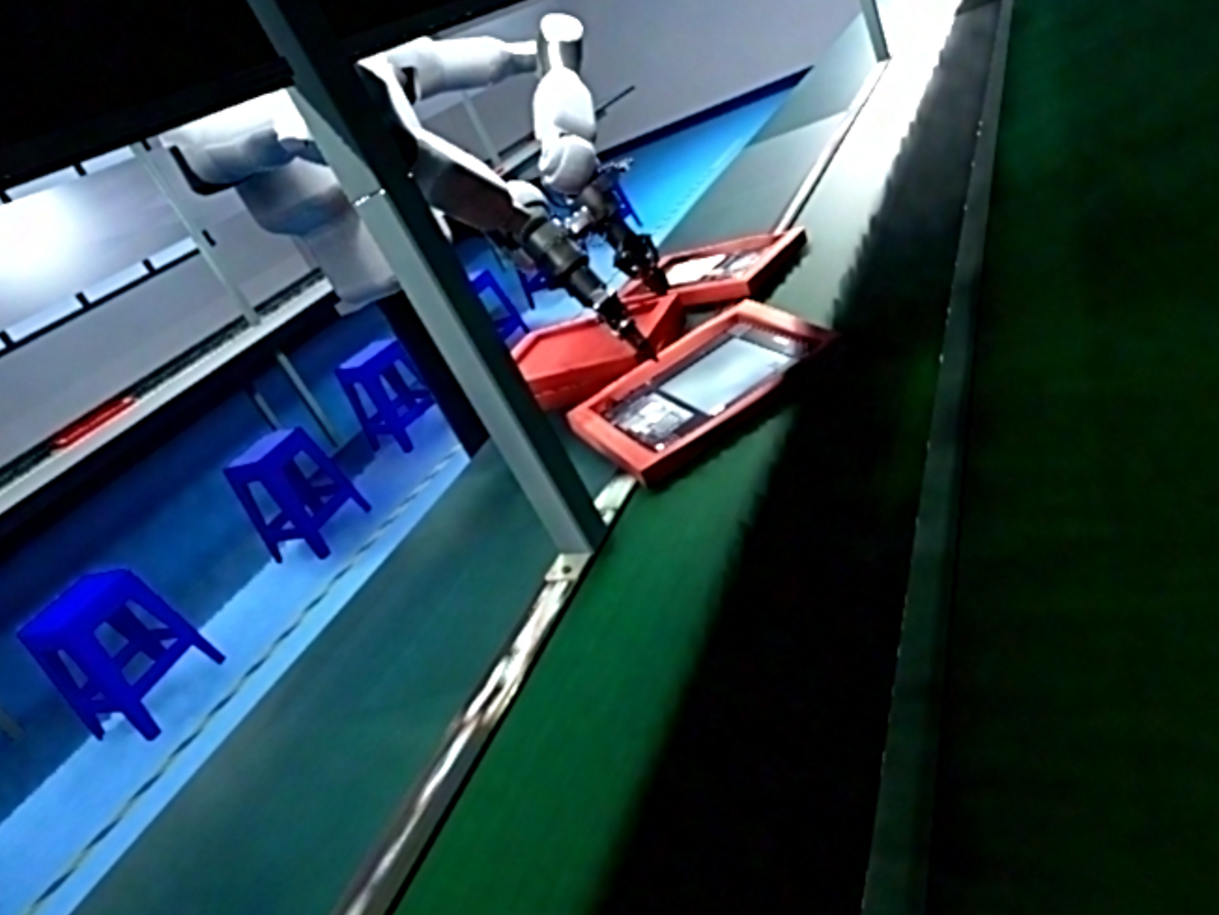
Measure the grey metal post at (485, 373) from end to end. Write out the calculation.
Actual span ≈ 43.0 cm
Edge pixels: (383, 190), (585, 553)
Span in the image = sqrt((585 - 383)^2 + (553 - 190)^2) = 415 px
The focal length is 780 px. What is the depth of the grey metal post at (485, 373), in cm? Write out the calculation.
Distance from the camera = focal length * actual span / span in the image = 780 * 43.0 / 415 = 80.8 cm
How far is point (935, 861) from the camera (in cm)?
45.2
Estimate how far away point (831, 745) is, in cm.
55.0
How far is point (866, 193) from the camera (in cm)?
154.9
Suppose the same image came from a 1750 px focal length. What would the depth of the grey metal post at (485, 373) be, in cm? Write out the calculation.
Distance from the camera = focal length * actual span / span in the image = 1750 * 43.0 / 415 = 181.3 cm
